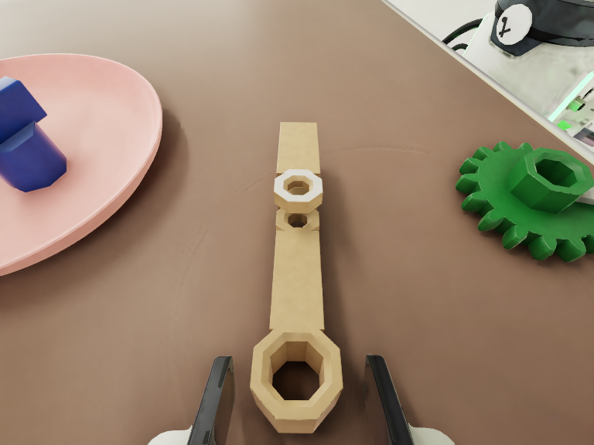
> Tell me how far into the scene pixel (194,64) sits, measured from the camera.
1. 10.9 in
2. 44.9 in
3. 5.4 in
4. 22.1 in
1
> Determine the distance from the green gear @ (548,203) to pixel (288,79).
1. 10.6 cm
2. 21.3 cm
2
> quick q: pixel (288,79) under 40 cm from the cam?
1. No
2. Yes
2
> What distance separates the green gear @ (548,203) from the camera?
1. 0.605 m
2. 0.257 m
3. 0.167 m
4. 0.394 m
3
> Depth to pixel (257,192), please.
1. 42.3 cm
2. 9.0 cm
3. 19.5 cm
3
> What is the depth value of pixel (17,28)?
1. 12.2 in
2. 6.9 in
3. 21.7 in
1
